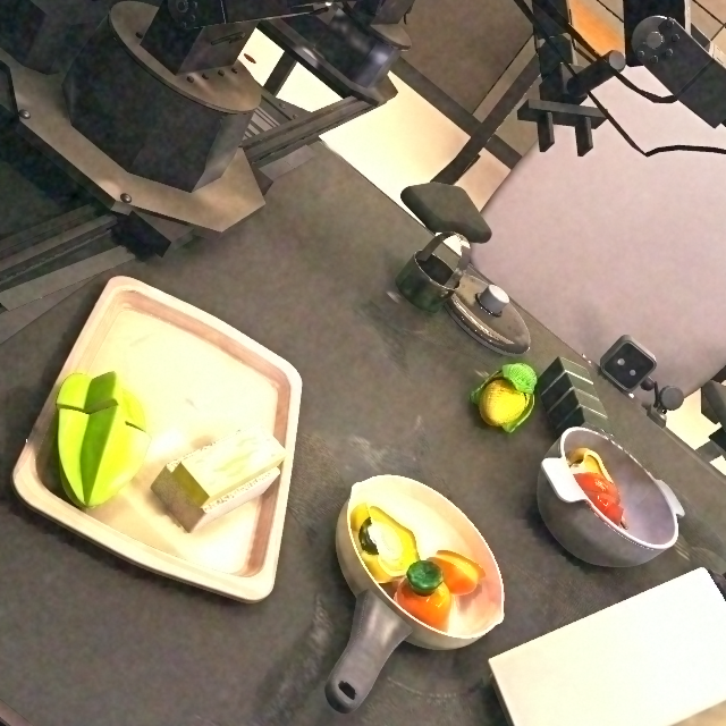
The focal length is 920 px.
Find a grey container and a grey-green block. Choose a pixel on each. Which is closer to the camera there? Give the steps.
Grey container: pixel (554, 495), depth ≈ 70.0 cm
Grey-green block: pixel (598, 408), depth ≈ 84.2 cm
Comparison: 70.0 < 84.2
Closer to the camera: grey container
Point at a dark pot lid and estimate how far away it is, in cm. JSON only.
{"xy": [479, 319], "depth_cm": 89.0}
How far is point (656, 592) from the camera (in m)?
0.527
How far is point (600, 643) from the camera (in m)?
0.522
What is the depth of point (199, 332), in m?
0.631
